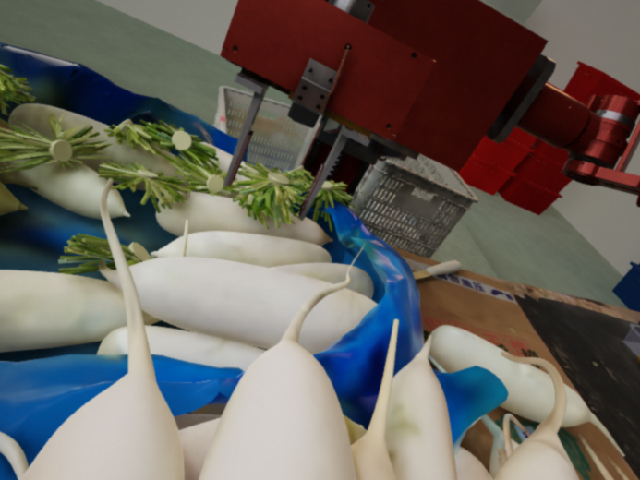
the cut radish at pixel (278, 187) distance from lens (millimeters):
423
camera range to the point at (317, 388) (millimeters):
200
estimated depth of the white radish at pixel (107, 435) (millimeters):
159
